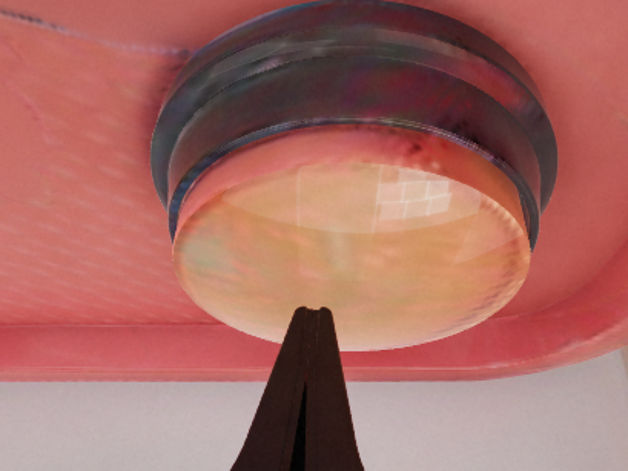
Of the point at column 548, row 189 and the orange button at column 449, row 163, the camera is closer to the orange button at column 449, row 163.
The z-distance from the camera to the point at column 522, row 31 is 4 in.
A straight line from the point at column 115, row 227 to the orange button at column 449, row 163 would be 4 in long.
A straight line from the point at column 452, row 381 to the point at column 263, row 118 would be 6 in long.
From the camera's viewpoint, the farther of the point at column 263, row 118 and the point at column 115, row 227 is the point at column 115, row 227.
